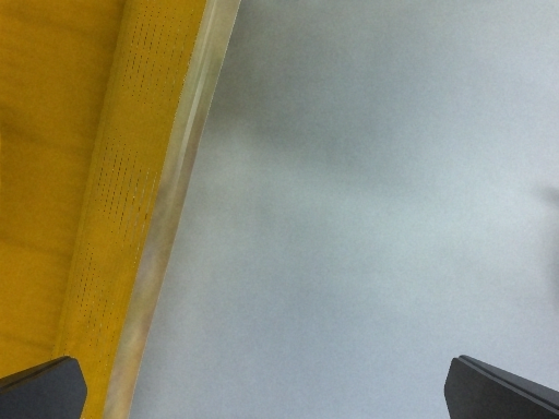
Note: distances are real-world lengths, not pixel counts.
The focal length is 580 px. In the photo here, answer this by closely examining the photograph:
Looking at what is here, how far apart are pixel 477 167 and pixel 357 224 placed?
5.3 cm

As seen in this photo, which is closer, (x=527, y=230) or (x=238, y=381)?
(x=527, y=230)

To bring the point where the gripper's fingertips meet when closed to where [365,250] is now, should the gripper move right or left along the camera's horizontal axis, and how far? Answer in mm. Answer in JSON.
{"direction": "right", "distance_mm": 39}

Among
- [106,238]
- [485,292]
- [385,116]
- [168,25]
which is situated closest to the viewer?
[168,25]

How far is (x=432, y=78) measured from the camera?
8.75 inches

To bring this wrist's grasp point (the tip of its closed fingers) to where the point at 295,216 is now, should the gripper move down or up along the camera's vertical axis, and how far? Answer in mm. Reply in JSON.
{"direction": "up", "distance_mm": 30}

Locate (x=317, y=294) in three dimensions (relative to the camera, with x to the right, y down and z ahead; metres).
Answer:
(0.016, 0.037, 0.250)

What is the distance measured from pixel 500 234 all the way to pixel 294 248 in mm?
86

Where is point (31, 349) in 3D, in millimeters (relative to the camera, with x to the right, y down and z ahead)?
(-107, 60, 247)

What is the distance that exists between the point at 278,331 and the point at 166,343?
0.051 metres

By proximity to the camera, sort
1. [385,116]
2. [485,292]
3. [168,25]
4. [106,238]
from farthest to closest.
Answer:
[485,292], [385,116], [106,238], [168,25]

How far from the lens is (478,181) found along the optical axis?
23.4 centimetres

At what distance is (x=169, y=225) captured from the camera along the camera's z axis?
16.3 centimetres

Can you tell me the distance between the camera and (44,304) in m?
0.241

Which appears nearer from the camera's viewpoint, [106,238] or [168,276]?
[106,238]

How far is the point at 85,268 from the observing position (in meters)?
0.224

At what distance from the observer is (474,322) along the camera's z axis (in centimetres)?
25.2

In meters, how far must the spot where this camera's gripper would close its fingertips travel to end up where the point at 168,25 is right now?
0.111

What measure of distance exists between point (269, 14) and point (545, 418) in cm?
17.8

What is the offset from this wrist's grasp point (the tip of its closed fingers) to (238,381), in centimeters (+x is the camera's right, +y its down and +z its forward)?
(-1.6, 4.6, 14.7)

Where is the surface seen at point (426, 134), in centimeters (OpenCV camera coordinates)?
(5.8, -3.0, 22.9)

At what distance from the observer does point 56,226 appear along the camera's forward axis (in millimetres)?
230

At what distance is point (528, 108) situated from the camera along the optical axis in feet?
0.738

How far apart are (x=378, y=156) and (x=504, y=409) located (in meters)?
0.152

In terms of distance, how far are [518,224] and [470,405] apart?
0.153m

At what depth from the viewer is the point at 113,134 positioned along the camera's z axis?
0.684 ft

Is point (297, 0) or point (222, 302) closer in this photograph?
point (297, 0)
